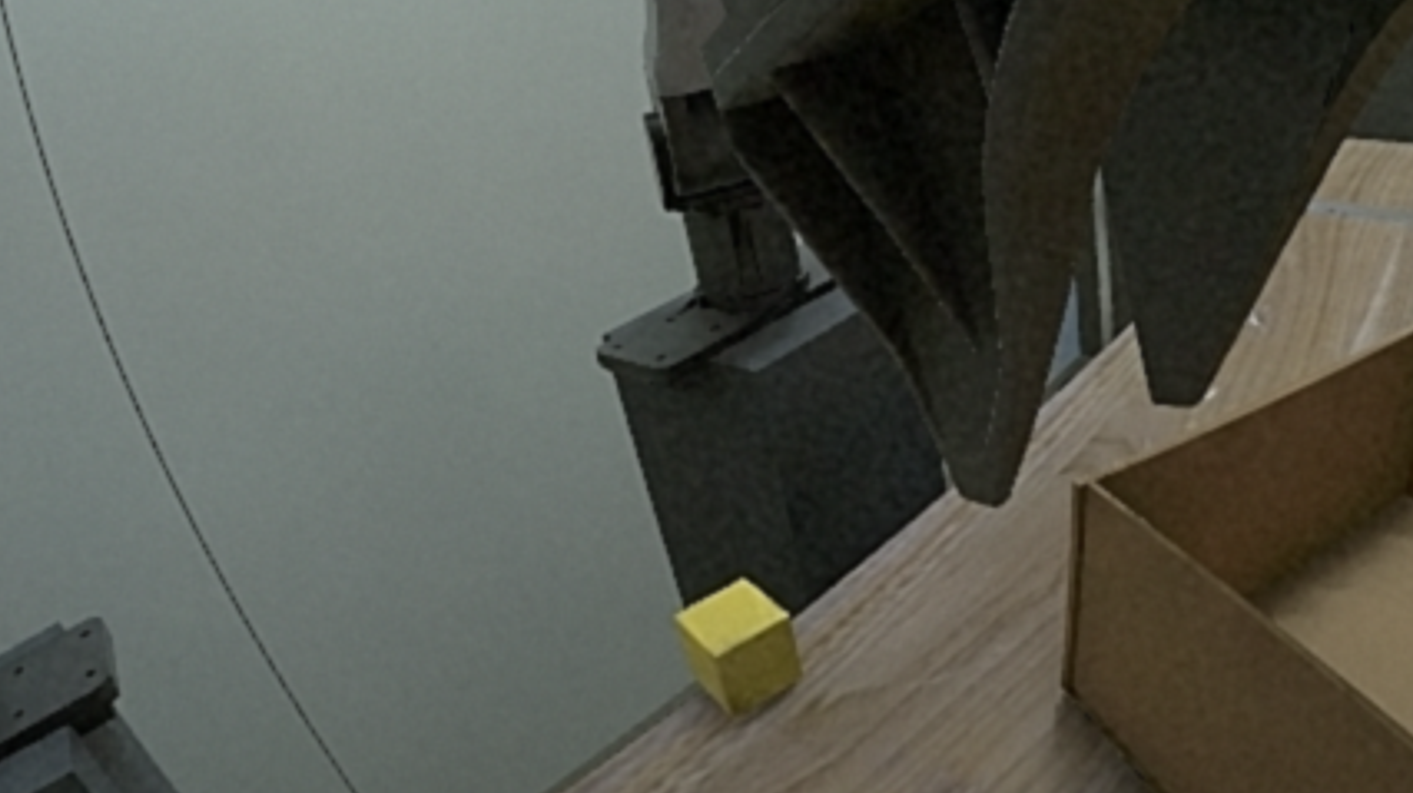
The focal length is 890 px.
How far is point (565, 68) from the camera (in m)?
1.124
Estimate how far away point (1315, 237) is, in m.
0.437
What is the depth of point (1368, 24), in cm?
9.4
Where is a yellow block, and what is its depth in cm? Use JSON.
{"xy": [744, 622], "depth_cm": 23.1}
